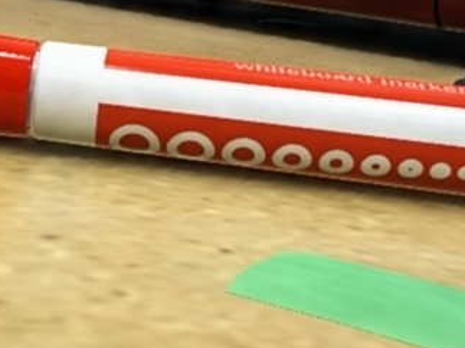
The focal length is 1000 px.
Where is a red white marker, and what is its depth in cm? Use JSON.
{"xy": [438, 150], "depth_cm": 15.7}
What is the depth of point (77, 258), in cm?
11.3
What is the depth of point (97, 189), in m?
0.145
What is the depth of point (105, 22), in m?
0.437
